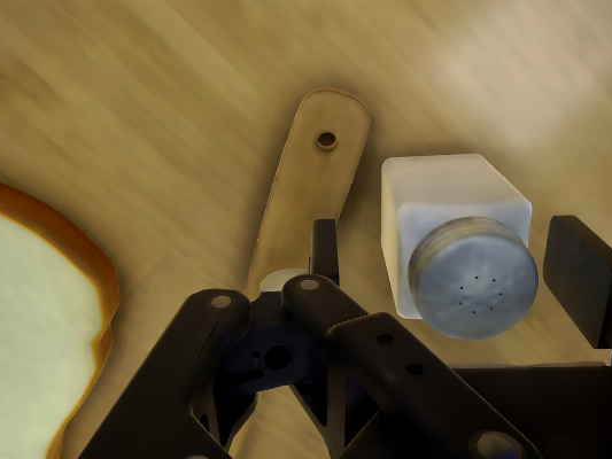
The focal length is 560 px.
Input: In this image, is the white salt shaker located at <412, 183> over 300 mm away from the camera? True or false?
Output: False.
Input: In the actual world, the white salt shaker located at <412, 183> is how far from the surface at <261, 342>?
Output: Roughly 71 mm.
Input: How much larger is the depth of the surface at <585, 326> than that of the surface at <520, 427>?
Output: My estimate is 57 mm.
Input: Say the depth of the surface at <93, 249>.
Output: Depth: 201 mm.
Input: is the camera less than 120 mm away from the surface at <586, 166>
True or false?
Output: False.
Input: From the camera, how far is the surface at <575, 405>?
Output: Depth: 86 mm.
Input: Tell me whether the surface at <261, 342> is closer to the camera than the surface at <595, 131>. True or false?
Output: True.
